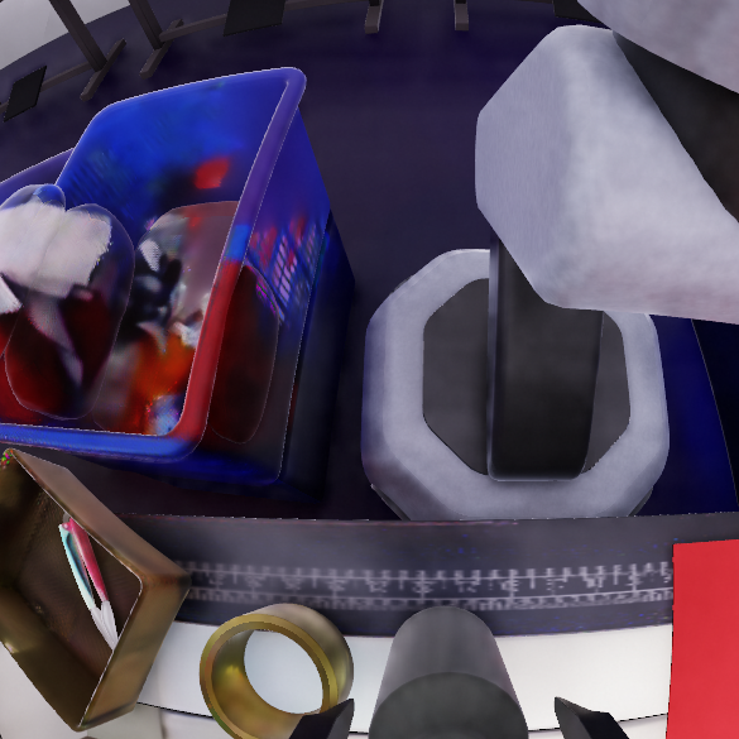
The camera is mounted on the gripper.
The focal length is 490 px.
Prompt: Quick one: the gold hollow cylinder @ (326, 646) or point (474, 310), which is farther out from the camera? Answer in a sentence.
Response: Point (474, 310) is further away.

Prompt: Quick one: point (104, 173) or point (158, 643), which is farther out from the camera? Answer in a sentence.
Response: Point (104, 173) is farther.

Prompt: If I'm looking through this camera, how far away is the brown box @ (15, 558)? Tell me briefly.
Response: Approximately 282 mm.

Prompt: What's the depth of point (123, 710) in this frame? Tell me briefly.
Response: Approximately 232 mm.

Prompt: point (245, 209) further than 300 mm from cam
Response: Yes

